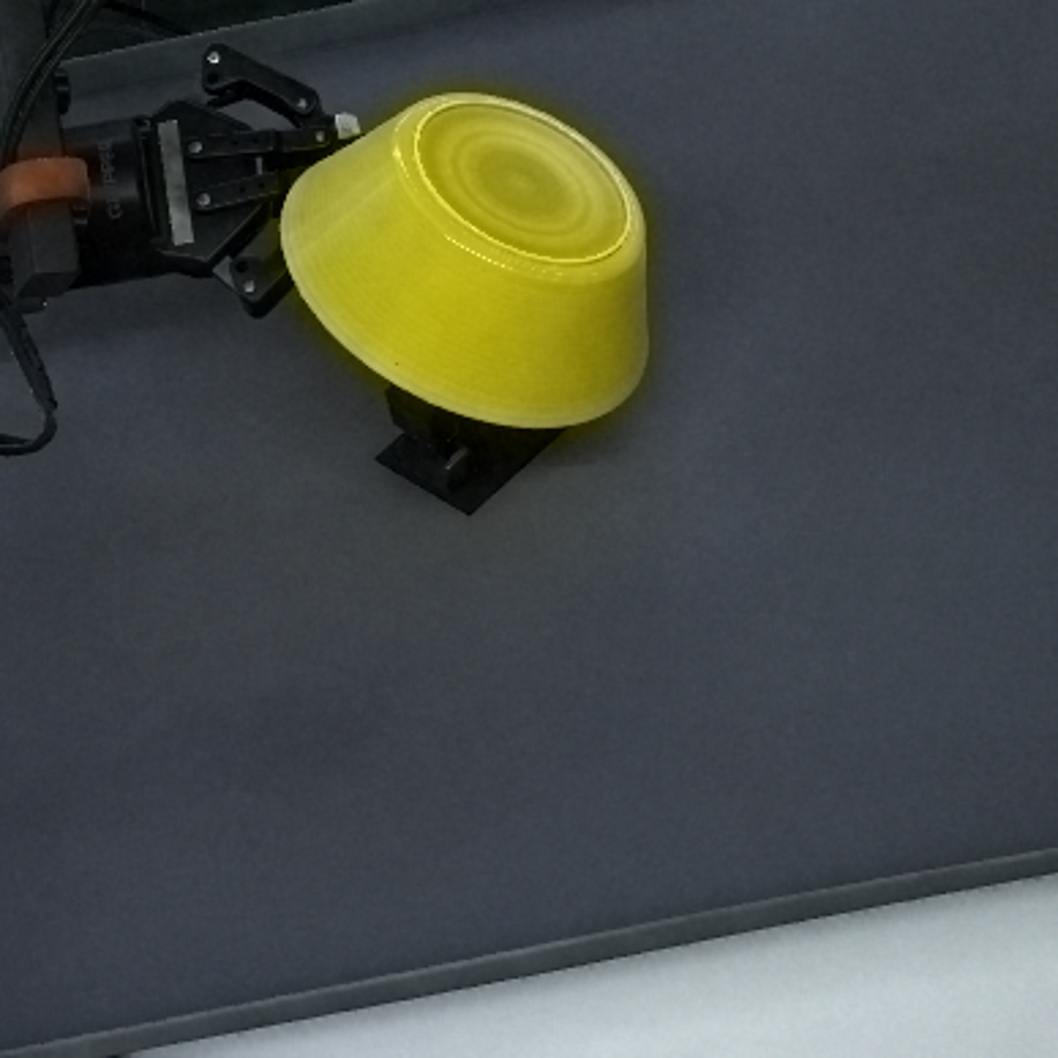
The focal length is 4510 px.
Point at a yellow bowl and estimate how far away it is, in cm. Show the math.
Pixel: (489, 194)
Edges: (286, 260), (646, 260)
Span in pixels = 646 - 286 = 360 px
Actual span ~ 15.7 cm
Depth = focal length * actual span / span in pixels = 4510 * 15.7 / 360 = 196.7 cm
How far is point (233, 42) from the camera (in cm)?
229.7
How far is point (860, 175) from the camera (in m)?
2.151
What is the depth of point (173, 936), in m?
1.906
